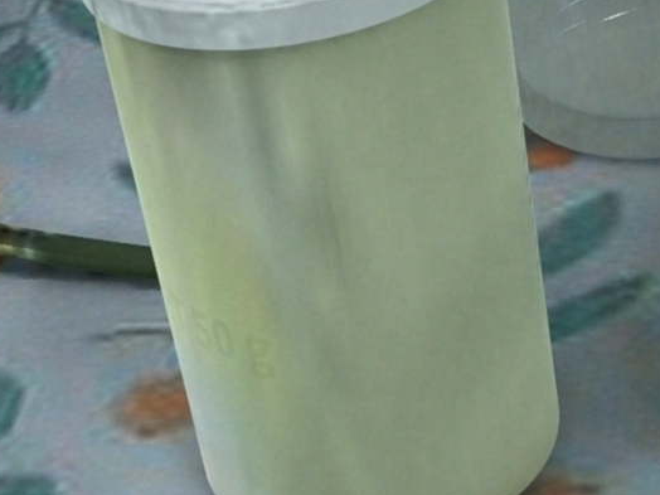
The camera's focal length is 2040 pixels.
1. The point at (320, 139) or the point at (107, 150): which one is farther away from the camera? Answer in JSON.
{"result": "point at (107, 150)"}
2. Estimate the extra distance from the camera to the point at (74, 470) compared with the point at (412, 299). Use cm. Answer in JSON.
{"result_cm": 7.0}
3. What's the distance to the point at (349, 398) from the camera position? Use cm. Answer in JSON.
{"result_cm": 38.7}
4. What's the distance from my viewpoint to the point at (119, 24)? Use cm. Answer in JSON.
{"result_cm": 35.7}
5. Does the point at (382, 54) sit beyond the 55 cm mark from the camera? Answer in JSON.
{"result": false}
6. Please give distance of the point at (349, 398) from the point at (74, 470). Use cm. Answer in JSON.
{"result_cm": 8.7}
